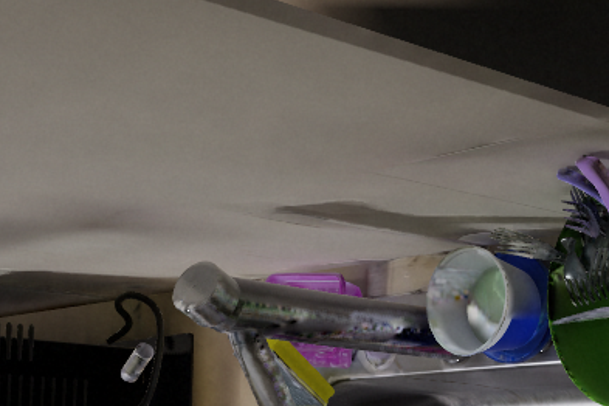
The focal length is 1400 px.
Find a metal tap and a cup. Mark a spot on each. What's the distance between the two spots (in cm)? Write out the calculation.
Metal tap: at (205, 295), depth ≈ 112.3 cm
Cup: at (473, 309), depth ≈ 131.1 cm
Difference across the image ≈ 21.7 cm
Depth difference = 131.1 − 112.3 = 18.8 cm
Straight-line distance = √(difference across the image² + depth difference²) = √(21.7² + 18.8²) = 28.7 cm
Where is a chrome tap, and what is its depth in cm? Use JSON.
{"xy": [360, 318], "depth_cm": 123.9}
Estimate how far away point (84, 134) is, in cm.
91.3
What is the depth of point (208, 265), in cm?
113.9
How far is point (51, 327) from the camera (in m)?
1.867
